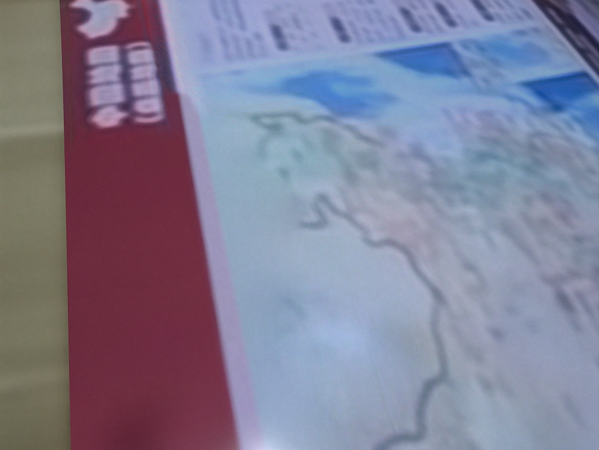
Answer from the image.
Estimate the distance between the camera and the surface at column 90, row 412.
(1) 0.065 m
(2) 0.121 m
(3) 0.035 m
2
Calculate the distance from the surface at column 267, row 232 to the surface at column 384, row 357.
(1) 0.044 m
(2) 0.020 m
1
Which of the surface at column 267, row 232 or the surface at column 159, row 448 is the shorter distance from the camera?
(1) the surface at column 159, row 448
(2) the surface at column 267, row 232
1
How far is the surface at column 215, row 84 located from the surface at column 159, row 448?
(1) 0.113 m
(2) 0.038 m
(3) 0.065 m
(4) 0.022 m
1
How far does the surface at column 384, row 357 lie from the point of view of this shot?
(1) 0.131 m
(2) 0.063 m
1
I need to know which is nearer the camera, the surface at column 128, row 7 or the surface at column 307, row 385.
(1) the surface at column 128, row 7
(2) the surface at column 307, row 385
2
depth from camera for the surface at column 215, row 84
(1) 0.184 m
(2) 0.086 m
1
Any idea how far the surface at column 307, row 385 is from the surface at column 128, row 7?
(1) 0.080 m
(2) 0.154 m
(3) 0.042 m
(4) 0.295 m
2
